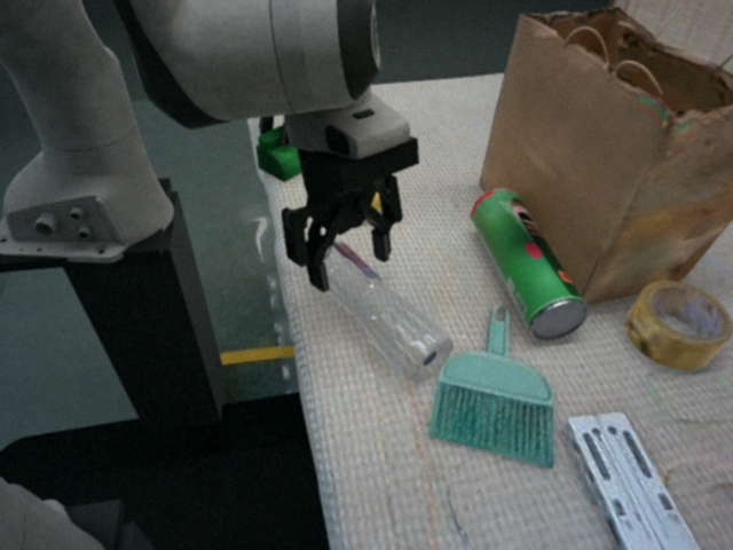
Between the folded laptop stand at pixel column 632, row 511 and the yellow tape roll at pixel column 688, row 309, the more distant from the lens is the yellow tape roll.
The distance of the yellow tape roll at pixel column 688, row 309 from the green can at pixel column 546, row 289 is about 0.20 m.
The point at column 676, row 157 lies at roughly 0.51 m from the camera.
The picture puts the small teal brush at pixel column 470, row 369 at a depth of 0.56 m.
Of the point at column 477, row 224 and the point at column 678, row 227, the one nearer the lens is the point at column 678, row 227.
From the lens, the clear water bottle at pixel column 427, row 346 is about 0.52 m away.
